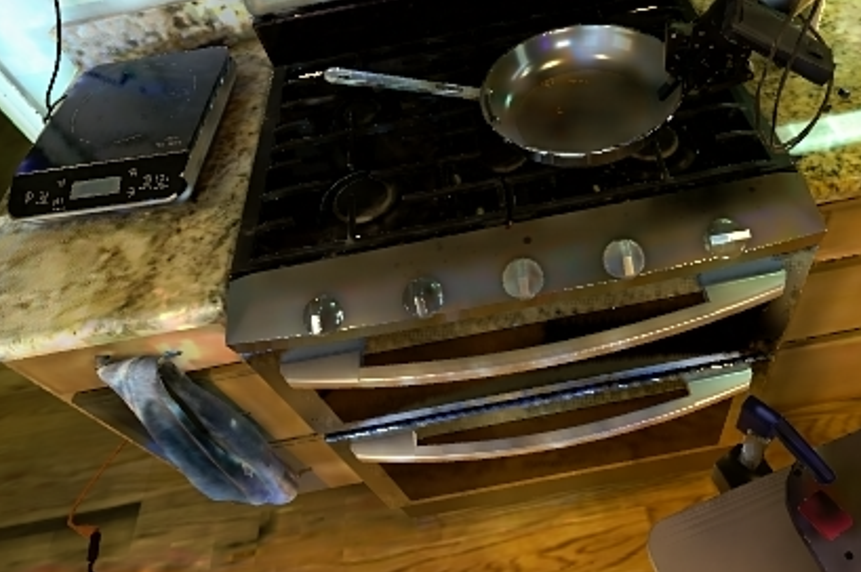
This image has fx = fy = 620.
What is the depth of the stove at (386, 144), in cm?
93.9
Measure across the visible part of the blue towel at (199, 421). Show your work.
True span ≈ 12.0 cm
Opposite edges: (166, 452), (222, 401)
Span in the image = sqrt((222 - 166)^2 + (452 - 401)^2) = 76 px
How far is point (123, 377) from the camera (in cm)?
87.6
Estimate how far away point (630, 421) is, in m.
0.992
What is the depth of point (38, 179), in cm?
91.9
